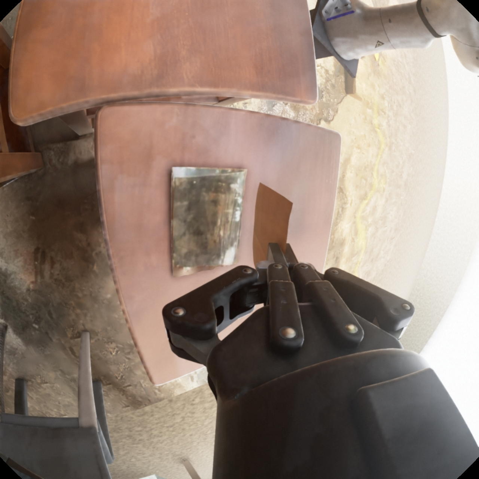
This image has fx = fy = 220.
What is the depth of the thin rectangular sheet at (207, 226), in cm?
26.9
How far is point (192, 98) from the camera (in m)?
0.377
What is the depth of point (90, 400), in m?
0.427
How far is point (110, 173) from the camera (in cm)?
18.1
